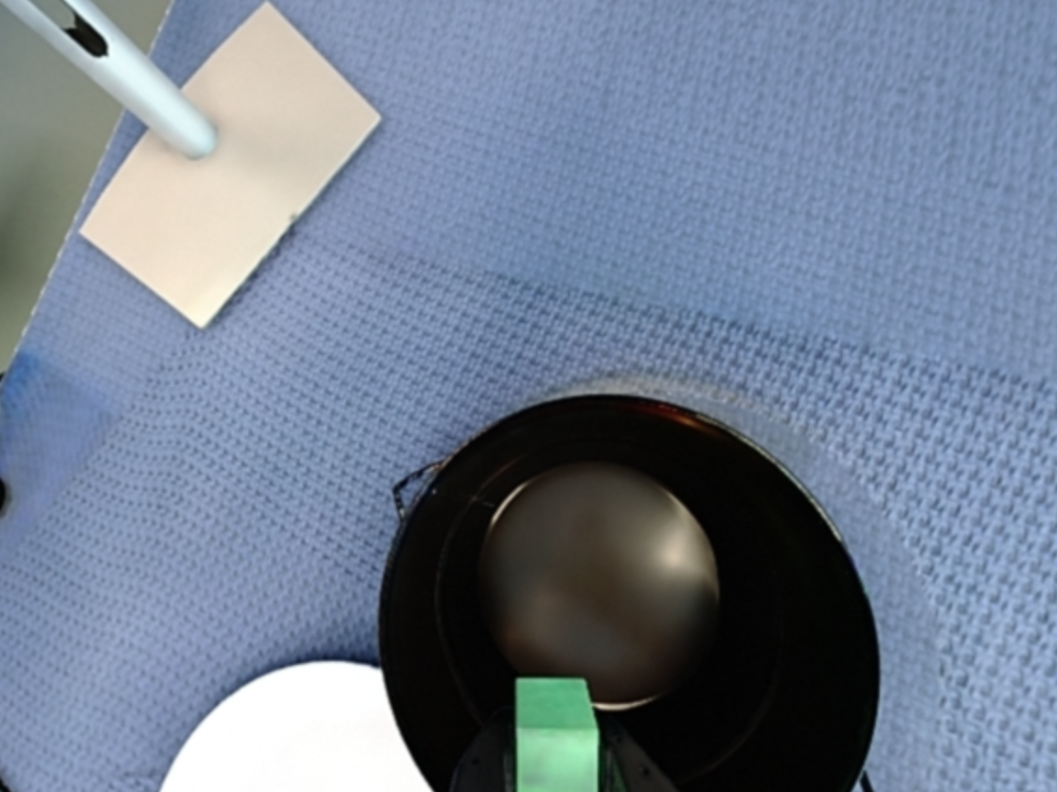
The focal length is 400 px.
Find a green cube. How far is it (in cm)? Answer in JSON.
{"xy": [563, 736], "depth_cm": 9.8}
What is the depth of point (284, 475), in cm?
27.0
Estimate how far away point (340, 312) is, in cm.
27.8
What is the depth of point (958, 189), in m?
0.214
